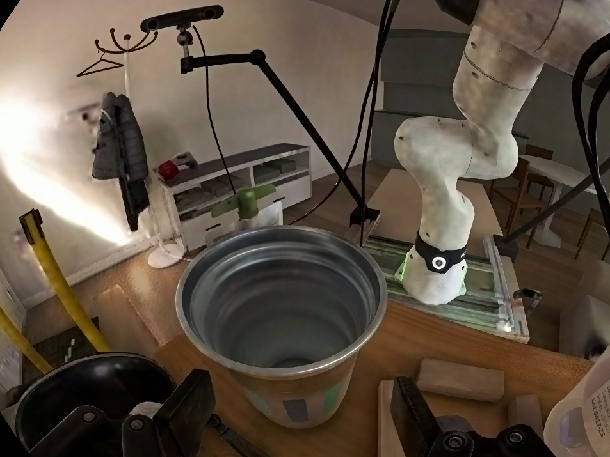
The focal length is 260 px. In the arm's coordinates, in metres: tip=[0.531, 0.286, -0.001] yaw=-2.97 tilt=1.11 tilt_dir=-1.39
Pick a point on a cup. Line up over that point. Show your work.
Cup: pixel (306, 332)
Where the gripper would land: (309, 426)
Offset right in the picture ≈ -0.004 m
Offset up in the picture ≈ 0.068 m
Picture right, in the arm's axes = (cos(yaw), sin(yaw)) = (cos(-2.97), sin(-2.97)) = (-0.985, -0.171)
Picture up, in the arm's axes = (-sin(yaw), cos(yaw)) = (0.171, -0.985)
Move = offset right * picture right + offset up * picture up = -0.004 * (-0.985, -0.171) + 0.068 * (0.171, -0.985) = (0.016, -0.066) m
Target = tip + move = (0.531, 0.286) + (0.016, -0.066) = (0.547, 0.220) m
Length of the move = sqrt(0.016^2 + (-0.066)^2) = 0.068 m
Lined up already (within 0.02 m)? 0.068 >= 0.02, so no
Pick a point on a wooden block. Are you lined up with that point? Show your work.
Wooden block: pixel (434, 375)
Where the gripper would land: (309, 426)
Offset right in the picture ≈ 0.096 m
Offset up in the picture ≈ 0.031 m
Picture right, in the arm's axes = (cos(yaw), sin(yaw)) = (cos(-2.97), sin(-2.97)) = (-0.985, -0.171)
Picture up, in the arm's axes = (-sin(yaw), cos(yaw)) = (0.171, -0.985)
Move = offset right * picture right + offset up * picture up = 0.096 * (-0.985, -0.171) + 0.031 * (0.171, -0.985) = (-0.089, -0.047) m
Target = tip + move = (0.531, 0.286) + (-0.089, -0.047) = (0.442, 0.239) m
Length of the move = sqrt((-0.089)^2 + (-0.047)^2) = 0.101 m
Lined up (within 0.02 m)? 0.101 >= 0.02, so no
